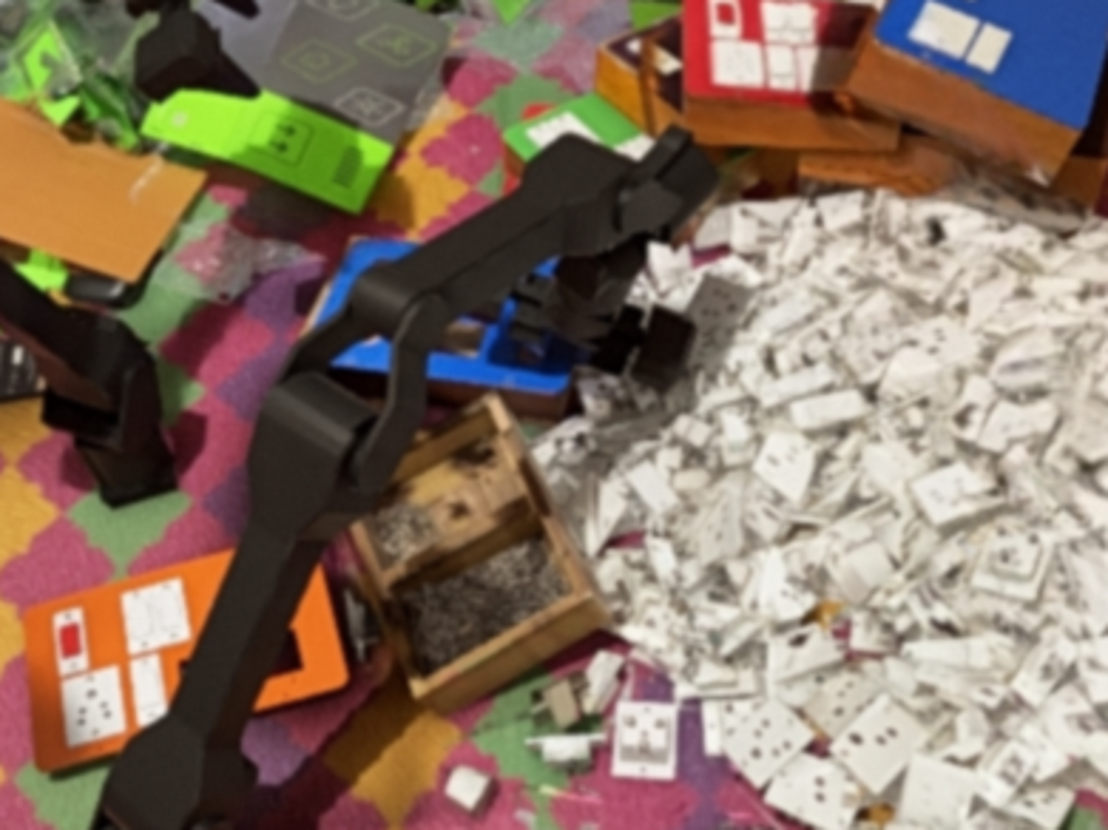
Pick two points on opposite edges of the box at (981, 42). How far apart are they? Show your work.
Physical size ≈ 17.3 cm
Edge pixels: (884, 1), (1096, 92)
Size in pixels = √((1096 - 884)² + (92 - 1)²) = 231 px
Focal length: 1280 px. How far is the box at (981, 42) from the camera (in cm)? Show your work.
Depth = focal length × physical size / size in pixels = 1280 × 17.3 / 231 = 95.9 cm
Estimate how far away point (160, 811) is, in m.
0.784
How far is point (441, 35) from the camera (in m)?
1.365
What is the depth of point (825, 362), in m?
1.000
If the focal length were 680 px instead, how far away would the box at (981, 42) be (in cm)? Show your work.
Depth = focal length × physical size / size in pixels = 680 × 17.3 / 231 = 50.9 cm
